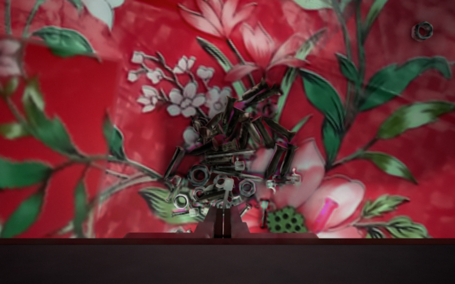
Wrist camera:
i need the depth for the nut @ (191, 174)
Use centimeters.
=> 22.8
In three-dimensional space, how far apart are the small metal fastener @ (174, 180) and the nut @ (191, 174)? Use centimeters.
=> 1.1
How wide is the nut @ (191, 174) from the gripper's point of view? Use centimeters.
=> 1.3
